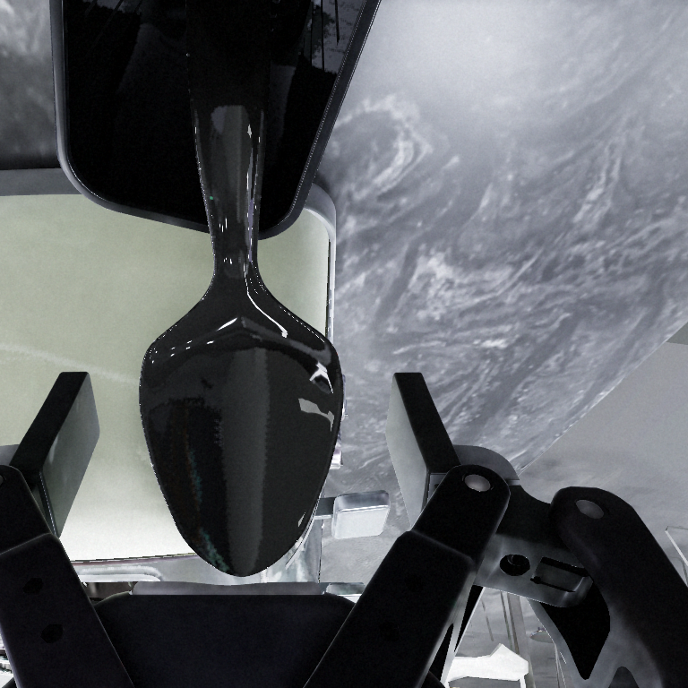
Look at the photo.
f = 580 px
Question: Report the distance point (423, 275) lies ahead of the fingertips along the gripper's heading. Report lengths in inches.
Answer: 6.2 in

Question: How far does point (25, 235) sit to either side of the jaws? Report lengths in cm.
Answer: left: 9.2 cm

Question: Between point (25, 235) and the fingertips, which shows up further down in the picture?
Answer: the fingertips

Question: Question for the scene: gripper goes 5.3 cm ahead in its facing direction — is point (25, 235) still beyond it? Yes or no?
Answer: yes

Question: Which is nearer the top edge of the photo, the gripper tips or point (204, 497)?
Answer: the gripper tips

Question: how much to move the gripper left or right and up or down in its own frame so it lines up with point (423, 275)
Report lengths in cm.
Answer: right: 9.2 cm, then down: 3.5 cm

